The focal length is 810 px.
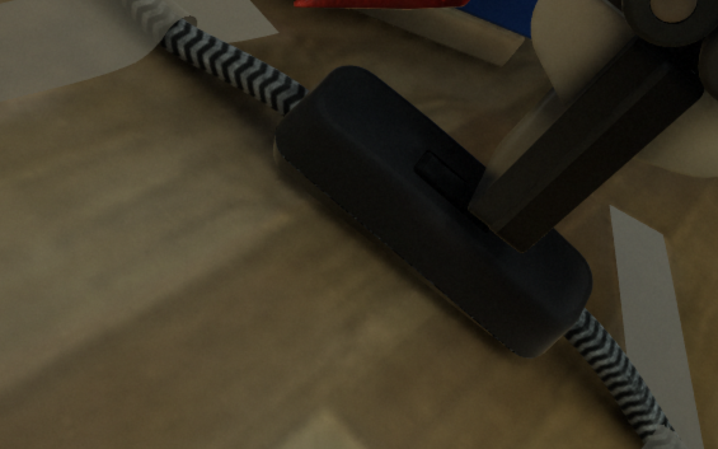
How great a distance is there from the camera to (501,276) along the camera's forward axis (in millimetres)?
134

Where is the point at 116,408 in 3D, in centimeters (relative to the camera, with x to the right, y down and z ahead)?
(-3.1, 2.3, 10.3)

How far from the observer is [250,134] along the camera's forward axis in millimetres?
148

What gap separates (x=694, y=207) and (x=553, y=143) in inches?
5.08

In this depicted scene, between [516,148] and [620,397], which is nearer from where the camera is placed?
[516,148]

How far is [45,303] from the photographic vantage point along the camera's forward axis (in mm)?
107

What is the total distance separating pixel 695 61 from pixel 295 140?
0.063m

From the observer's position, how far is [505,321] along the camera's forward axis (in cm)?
13.9

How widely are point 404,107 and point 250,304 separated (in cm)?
4.2

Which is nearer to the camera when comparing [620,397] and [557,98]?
[557,98]

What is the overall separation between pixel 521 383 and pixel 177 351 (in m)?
0.063

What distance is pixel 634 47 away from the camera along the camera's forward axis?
0.330 feet

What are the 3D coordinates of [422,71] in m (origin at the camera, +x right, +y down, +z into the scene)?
(0.015, -0.036, 0.192)

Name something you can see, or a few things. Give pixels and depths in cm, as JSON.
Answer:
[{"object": "black lamp cord switch", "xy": [337, 160], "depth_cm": 13.4}]

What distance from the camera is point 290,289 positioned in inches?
5.11

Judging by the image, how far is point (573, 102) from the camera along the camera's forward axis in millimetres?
109

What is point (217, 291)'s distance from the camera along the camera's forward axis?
0.401 feet
